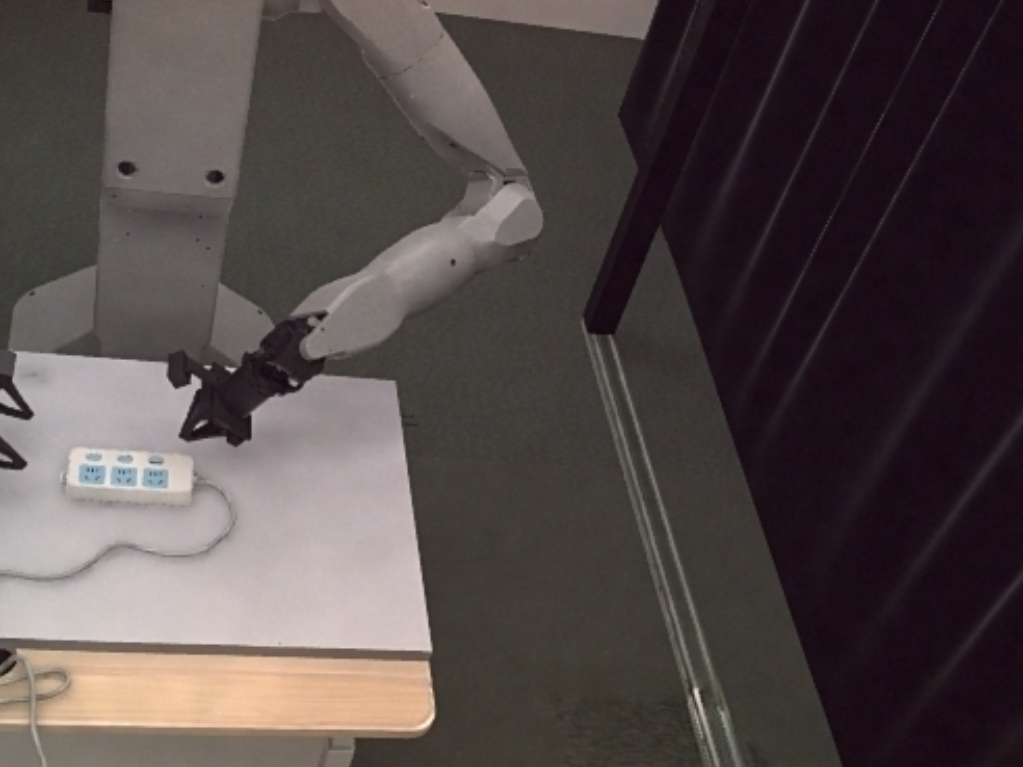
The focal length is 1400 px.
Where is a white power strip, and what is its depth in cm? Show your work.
Location: (156, 474)
Edges: (62, 472), (203, 481)
Apparent span = sqrt((203 - 62)^2 + (481 - 472)^2) = 141 px
Physical span ≈ 18.9 cm
Depth = focal length * physical span / apparent span = 1400 * 18.9 / 141 = 187.7 cm
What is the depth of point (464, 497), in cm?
294.2
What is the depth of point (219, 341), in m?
2.520
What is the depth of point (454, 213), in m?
2.048
